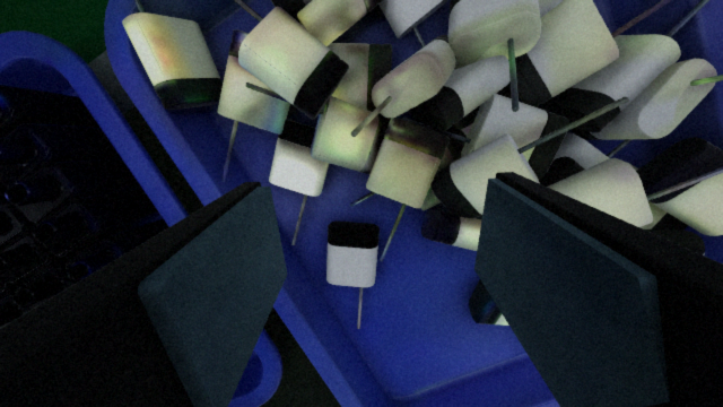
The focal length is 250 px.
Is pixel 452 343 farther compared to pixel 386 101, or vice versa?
pixel 452 343

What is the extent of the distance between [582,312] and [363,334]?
0.717 feet

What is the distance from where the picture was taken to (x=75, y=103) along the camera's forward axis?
17.3 cm

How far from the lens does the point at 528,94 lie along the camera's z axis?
14.7cm

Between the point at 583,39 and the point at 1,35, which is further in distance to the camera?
the point at 1,35

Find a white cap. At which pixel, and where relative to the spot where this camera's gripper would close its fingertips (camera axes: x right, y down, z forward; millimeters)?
[360, 243], offset (-5, 22, 115)

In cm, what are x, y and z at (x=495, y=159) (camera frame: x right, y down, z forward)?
(7.1, -2.3, 13.3)

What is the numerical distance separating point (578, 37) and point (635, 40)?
3.7 centimetres

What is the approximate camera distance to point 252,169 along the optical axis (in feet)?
0.646

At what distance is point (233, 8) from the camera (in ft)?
0.557

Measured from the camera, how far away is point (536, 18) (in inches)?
4.67

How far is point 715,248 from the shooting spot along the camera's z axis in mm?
172

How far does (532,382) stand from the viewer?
0.206 m

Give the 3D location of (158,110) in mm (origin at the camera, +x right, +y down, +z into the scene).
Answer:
(-127, -58, 157)

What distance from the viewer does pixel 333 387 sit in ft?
0.658

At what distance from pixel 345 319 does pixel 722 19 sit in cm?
29.8

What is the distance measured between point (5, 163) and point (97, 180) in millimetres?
36
